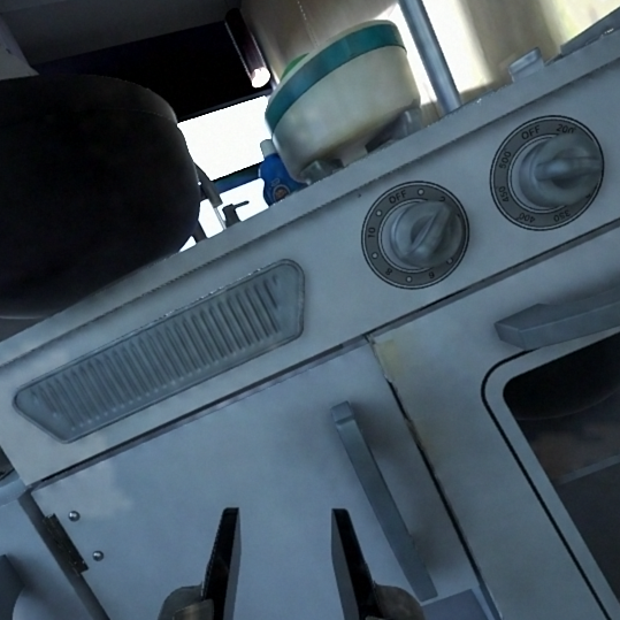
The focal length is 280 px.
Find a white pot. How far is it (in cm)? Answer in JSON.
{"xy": [324, 115], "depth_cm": 19.8}
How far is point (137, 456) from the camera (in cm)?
17.8
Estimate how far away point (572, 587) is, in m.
0.179
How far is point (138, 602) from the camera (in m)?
0.192
